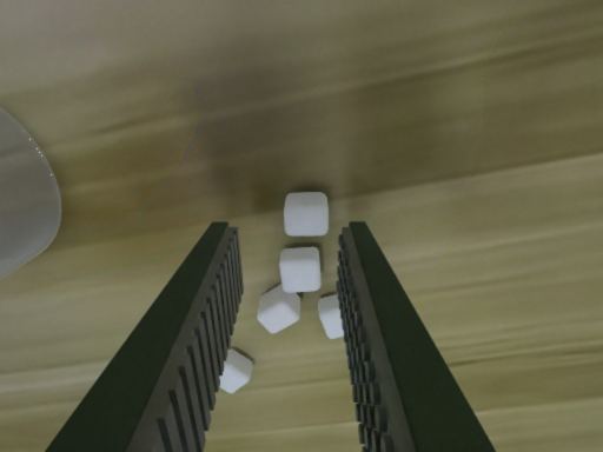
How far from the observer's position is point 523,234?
0.142m

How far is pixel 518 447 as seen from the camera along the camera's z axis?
0.683 ft

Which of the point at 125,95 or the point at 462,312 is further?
the point at 462,312

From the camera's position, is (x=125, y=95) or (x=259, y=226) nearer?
(x=125, y=95)

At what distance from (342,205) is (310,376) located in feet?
0.332

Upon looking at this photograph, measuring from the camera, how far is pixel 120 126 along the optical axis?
0.415 ft

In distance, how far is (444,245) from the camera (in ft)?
0.477

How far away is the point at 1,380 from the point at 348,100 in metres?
0.239

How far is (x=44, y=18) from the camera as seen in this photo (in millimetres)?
111

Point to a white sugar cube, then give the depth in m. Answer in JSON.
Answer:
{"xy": [309, 214], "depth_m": 0.122}

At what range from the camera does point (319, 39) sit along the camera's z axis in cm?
11.2

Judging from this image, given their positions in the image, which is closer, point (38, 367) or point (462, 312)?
point (462, 312)

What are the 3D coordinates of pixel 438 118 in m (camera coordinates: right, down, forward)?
(0.049, -0.038, 0.122)

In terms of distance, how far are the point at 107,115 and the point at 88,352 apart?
0.420 ft

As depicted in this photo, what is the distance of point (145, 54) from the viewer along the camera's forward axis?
11.5 cm

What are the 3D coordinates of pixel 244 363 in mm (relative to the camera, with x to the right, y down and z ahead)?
(-29, 69, 174)

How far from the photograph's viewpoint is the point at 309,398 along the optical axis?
0.633 ft

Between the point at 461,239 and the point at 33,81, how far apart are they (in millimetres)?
172
